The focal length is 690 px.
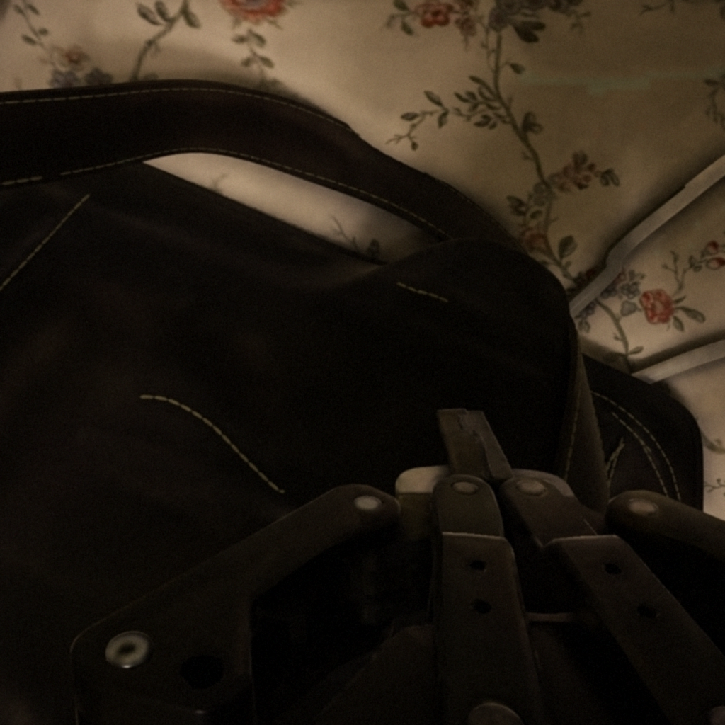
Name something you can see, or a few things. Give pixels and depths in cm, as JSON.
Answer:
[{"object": "clothes hanger", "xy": [634, 236], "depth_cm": 28.7}]

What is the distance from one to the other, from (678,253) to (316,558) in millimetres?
249

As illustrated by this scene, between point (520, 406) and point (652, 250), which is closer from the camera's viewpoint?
point (520, 406)

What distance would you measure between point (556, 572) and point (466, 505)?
0.071ft

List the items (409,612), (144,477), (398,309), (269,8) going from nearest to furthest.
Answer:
1. (409,612)
2. (144,477)
3. (398,309)
4. (269,8)

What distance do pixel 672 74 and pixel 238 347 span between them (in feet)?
0.665

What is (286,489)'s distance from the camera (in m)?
0.207

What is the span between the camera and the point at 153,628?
89 mm

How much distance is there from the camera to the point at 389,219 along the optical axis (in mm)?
299

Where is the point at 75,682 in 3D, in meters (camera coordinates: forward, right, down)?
(0.084, -0.035, 0.039)

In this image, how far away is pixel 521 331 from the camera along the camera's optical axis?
0.738ft

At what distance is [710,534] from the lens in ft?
0.374

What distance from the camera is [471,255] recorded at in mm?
239

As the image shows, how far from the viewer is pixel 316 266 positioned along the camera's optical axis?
27.8 cm

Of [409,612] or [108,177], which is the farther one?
[108,177]

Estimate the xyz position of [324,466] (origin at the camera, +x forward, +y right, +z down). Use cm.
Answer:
(21.2, -1.2, 3.2)

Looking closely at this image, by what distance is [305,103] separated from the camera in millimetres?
290

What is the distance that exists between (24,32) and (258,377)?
196mm
